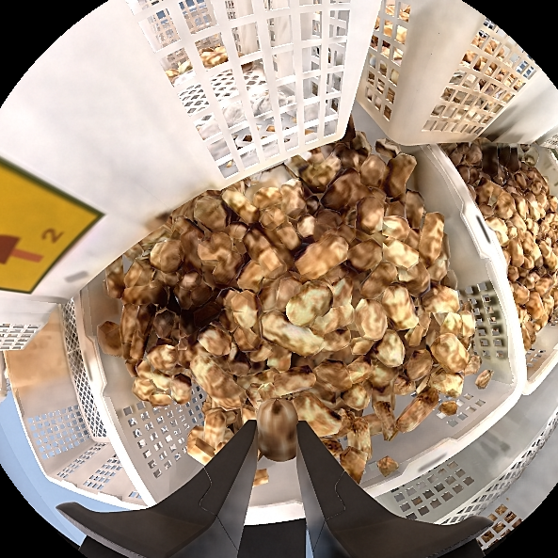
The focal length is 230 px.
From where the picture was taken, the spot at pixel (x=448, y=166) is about fifteen centimetres away.
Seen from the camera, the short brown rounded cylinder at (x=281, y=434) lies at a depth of seven centimetres.
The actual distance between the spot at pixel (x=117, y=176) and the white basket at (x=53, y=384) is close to forty-nine centimetres.
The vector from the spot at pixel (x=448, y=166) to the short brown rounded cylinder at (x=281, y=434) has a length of twenty-three centimetres.
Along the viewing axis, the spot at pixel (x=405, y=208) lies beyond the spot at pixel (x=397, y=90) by seven centimetres.
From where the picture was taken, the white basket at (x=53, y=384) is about twenty-seven centimetres away.
